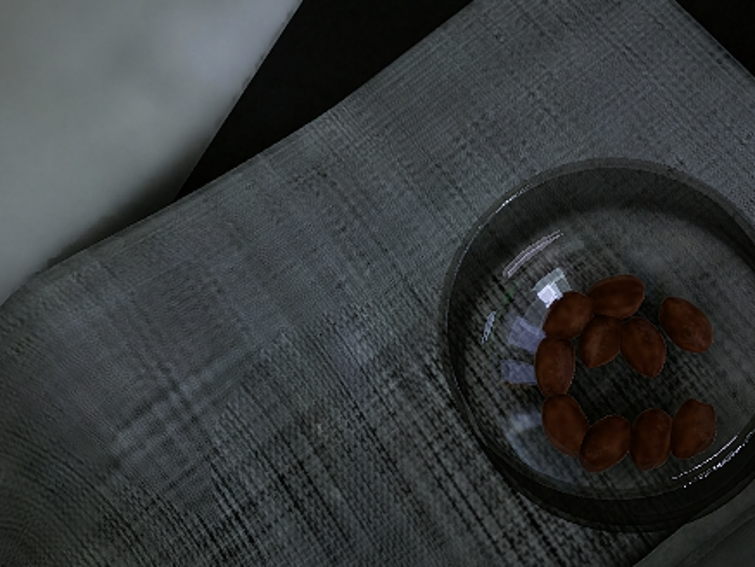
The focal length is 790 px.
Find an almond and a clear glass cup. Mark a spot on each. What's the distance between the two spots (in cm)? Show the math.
Almond: at (555, 412), depth ≈ 25.0 cm
Clear glass cup: at (659, 249), depth ≈ 24.5 cm
Offset in the image plane ≈ 6.0 cm
Depth offset = 25.0 - 24.5 = 0.5 cm
Total distance = sqrt(offset in the image plane^2 + depth offset^2) = sqrt(6.0^2 + 0.5^2) = 6.0 cm
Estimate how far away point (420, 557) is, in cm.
26.3
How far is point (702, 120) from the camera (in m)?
0.274
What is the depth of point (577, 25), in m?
0.293
